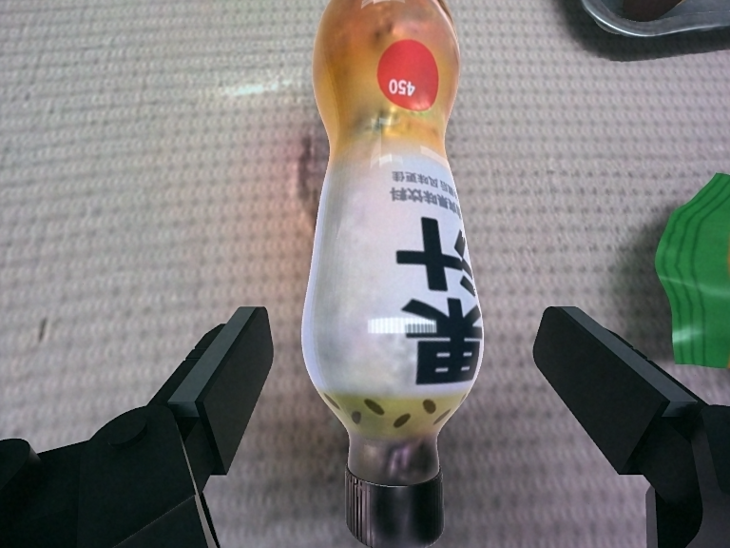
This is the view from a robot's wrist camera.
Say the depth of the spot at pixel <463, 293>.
87 mm
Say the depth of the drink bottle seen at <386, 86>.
104 mm
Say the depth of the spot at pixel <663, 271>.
119 mm
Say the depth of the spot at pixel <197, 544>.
30 mm
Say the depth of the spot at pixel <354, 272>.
85 mm
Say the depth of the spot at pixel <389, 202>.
89 mm
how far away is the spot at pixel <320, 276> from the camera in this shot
93 mm
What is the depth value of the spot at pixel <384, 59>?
103 mm
